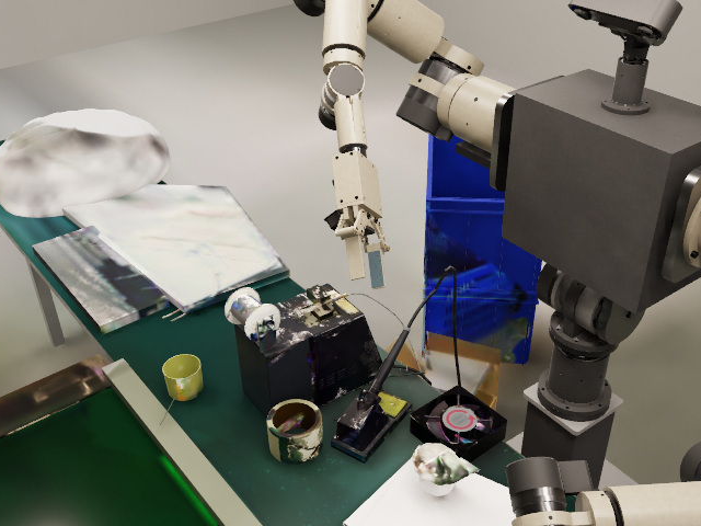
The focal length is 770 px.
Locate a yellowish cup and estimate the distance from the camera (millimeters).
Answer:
(191, 385), 1399 millimeters

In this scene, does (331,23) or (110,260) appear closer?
(331,23)

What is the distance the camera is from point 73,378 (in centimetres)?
149.3

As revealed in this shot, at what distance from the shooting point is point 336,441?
1298mm

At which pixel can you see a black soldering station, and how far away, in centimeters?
(296,359), 130.0 centimeters

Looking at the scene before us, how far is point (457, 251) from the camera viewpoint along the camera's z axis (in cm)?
238.5

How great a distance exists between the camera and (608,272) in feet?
3.835

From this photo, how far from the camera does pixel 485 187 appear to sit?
110.52 inches

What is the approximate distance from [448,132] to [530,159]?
0.826 feet

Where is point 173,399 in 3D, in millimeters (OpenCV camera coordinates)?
(-318, 246, 1391)

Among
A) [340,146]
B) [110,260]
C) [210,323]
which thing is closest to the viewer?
[340,146]

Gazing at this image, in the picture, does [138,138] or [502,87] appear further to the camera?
[138,138]

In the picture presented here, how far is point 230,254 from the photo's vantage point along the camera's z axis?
5.849 feet

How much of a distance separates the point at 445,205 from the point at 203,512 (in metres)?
1.318

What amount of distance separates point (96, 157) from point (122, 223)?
0.778ft

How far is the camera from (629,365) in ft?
8.487

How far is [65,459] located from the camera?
1.330m

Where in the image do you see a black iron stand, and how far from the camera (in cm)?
(370,419), 129.1 cm

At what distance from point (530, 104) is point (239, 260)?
2.695 ft

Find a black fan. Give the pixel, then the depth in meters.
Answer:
(455,408), 1.328 meters

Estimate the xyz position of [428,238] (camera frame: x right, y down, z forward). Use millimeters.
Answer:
(241, -76, 2370)
